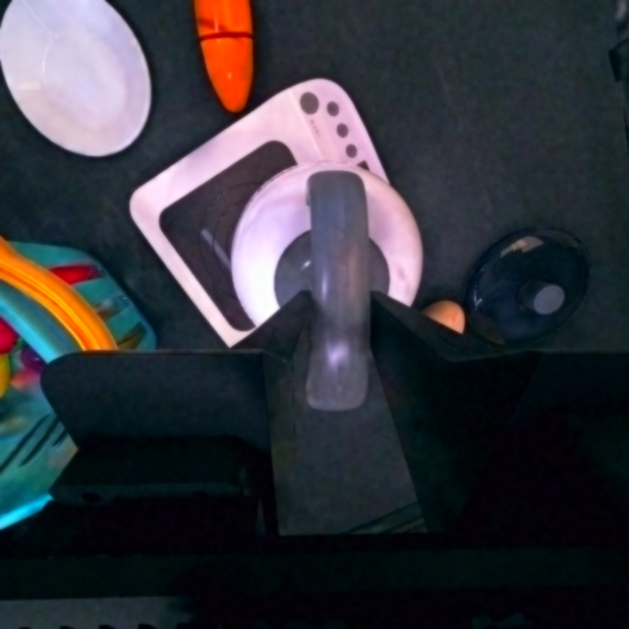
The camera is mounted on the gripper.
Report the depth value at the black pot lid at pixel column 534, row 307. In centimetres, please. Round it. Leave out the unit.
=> 25
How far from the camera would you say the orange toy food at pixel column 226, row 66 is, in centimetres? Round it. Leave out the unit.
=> 19
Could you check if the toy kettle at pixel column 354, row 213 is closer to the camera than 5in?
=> yes
